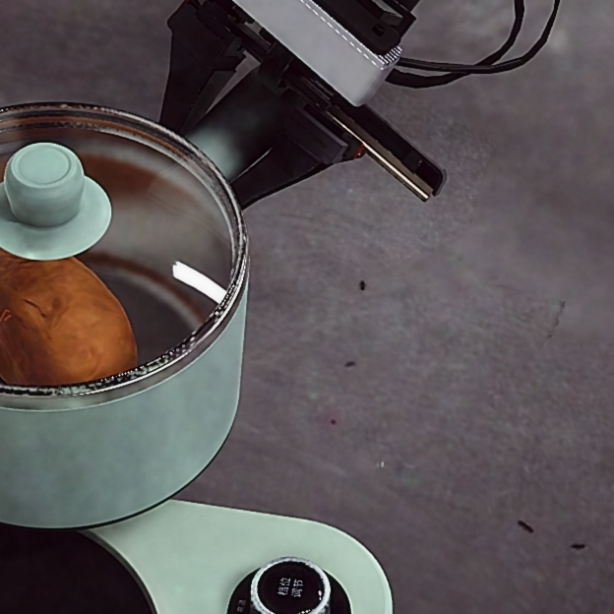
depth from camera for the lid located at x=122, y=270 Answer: 837 mm from the camera.
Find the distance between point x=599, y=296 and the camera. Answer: Around 1102 mm.
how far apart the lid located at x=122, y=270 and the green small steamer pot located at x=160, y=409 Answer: Best guess: 56 mm.
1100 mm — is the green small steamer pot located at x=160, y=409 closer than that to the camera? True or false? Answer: True.
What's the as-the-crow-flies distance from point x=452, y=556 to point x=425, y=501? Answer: I get 33 mm.
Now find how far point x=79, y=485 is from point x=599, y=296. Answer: Around 349 mm, point to point.
